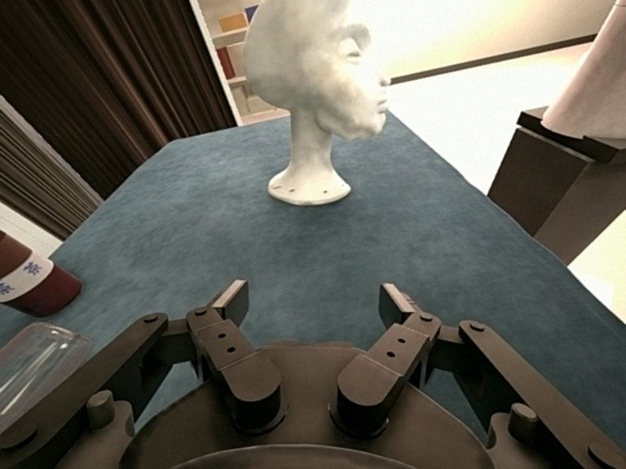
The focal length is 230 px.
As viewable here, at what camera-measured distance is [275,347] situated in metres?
0.081

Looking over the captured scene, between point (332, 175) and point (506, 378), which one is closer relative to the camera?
point (506, 378)

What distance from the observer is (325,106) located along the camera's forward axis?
0.864ft

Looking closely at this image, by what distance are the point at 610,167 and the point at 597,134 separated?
5.5cm

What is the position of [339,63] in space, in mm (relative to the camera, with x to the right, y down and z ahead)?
(27, -175, 230)

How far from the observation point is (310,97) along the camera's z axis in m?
0.263

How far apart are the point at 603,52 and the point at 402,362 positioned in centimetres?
50.3

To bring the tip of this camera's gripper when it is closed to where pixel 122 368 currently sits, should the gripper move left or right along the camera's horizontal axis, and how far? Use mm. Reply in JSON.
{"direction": "left", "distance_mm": 60}

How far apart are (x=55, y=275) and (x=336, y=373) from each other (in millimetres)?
389

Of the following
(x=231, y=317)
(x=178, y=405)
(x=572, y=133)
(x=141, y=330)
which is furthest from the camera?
(x=572, y=133)

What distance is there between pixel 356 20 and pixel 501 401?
308mm

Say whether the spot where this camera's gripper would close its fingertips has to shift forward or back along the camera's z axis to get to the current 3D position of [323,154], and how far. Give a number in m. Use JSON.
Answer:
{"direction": "forward", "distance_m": 0.182}

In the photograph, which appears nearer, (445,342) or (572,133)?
(445,342)

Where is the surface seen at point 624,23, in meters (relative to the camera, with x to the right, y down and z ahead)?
(0.376, -0.255, 0.272)

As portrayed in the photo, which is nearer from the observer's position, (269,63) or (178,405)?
(178,405)

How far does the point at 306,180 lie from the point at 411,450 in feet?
1.099

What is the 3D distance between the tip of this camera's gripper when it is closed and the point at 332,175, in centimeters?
24.6

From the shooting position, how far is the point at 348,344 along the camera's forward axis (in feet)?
0.279

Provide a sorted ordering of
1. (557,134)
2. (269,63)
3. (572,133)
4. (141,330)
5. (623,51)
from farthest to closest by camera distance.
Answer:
(557,134)
(572,133)
(623,51)
(269,63)
(141,330)

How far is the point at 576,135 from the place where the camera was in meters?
0.334

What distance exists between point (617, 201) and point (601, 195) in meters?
0.044

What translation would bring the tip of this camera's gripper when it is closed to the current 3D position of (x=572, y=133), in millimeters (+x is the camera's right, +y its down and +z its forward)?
(388, -190, 184)

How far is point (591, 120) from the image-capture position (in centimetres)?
31.9

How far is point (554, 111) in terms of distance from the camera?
0.359m

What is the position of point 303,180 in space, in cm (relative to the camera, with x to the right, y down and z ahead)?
(-1.5, -8.6, 35.6)

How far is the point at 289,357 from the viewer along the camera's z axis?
3.01 inches

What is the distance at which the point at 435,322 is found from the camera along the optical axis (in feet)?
0.319
